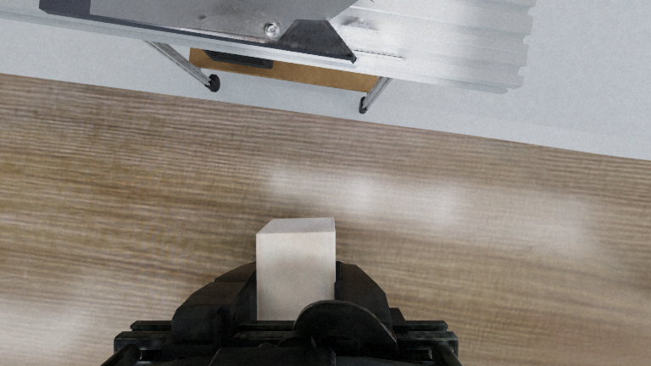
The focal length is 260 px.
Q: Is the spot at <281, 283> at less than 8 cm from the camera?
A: No.
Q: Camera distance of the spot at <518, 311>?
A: About 17.5 cm.
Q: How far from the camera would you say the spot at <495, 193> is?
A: About 17.0 cm.
